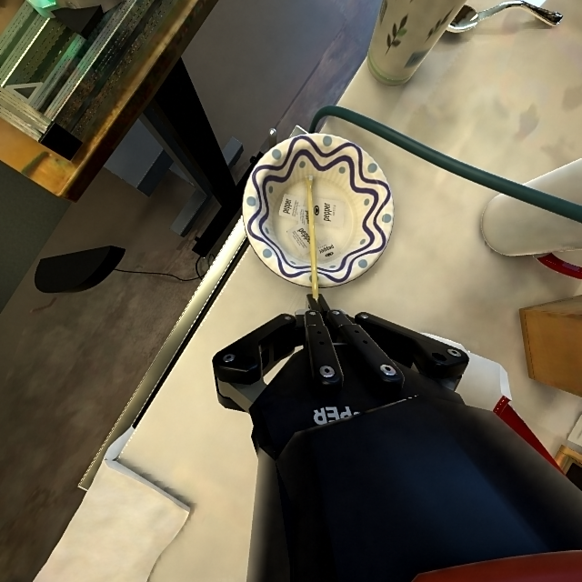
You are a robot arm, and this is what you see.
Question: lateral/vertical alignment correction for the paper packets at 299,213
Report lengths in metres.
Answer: left 0.008 m, up 0.083 m

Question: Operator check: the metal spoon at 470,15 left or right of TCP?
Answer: right

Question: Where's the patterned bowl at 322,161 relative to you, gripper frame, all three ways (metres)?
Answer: right 0.014 m, up 0.133 m, forward 0.063 m

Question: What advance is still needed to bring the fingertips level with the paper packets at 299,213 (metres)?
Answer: about 0.062 m

